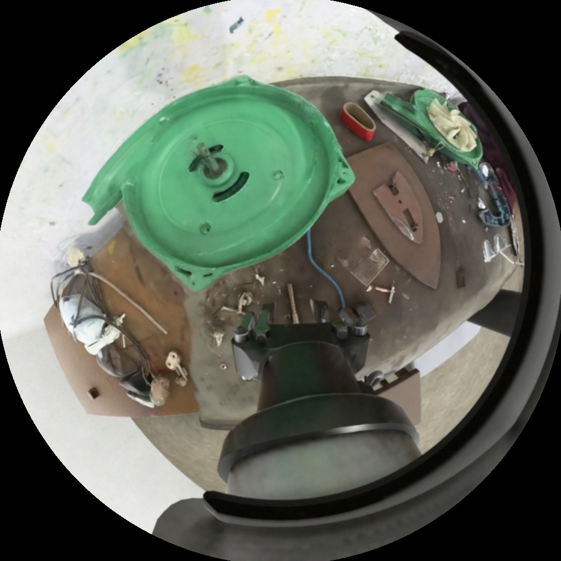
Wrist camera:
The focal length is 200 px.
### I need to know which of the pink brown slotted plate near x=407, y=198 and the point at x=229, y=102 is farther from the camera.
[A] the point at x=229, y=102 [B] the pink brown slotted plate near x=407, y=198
[B] the pink brown slotted plate near x=407, y=198

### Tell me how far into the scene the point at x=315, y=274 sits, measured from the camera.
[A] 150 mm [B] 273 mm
[B] 273 mm

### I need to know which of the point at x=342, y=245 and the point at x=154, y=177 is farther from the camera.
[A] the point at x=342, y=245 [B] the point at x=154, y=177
[A] the point at x=342, y=245

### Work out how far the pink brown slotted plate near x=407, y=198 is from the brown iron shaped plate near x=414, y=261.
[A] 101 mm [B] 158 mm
[A] 101 mm

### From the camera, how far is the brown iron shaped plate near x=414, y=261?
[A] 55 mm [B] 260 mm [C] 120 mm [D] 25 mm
[B] 260 mm

